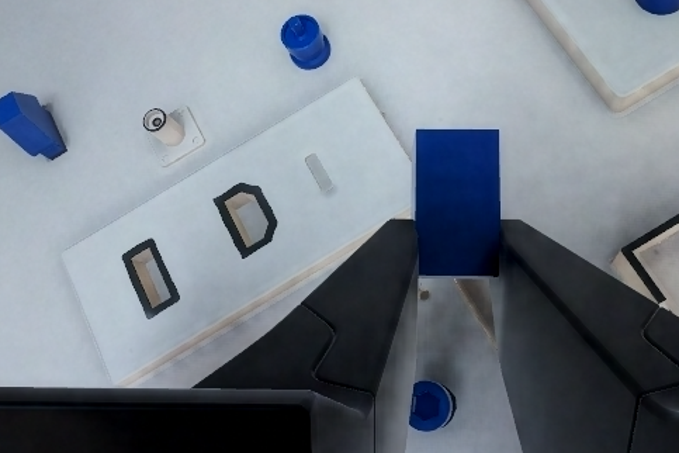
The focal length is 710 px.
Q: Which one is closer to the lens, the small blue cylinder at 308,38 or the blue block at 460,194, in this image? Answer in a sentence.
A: In the comparison between the small blue cylinder at 308,38 and the blue block at 460,194, the closer to the camera is the blue block.
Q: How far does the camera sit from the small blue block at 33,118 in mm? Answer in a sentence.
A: In camera coordinates, the small blue block at 33,118 has a depth of 244 millimetres.
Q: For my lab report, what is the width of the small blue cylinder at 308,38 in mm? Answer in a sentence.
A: The real width of the small blue cylinder at 308,38 is roughly 13 millimetres.
